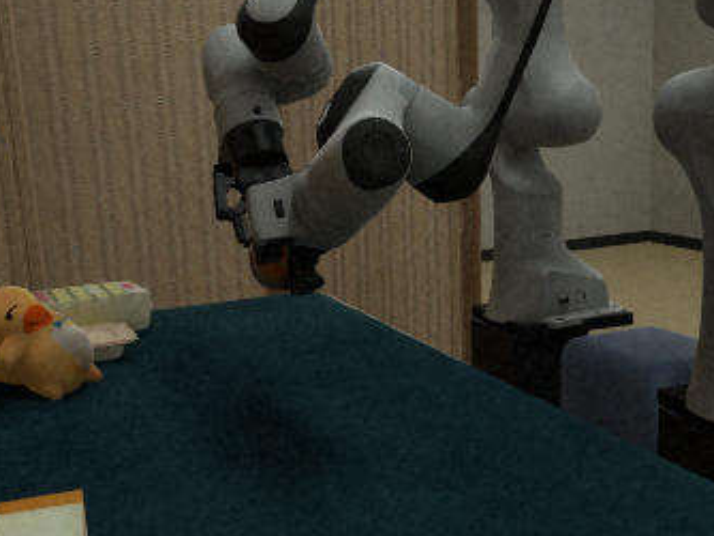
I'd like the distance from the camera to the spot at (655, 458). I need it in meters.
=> That's 0.96m.
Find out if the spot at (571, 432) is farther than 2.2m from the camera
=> No
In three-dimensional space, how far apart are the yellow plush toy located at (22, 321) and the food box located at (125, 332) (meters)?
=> Close to 0.24m.
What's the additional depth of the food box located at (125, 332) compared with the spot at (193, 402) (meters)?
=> Something like 0.25m.
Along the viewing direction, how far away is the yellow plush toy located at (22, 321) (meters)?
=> The camera is 1.20m from the yellow plush toy located at (22, 321).
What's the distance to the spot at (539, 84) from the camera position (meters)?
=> About 1.38m from the camera.
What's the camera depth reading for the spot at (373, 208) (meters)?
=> The depth is 0.89m.
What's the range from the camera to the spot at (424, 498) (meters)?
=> I'd say 0.88m.
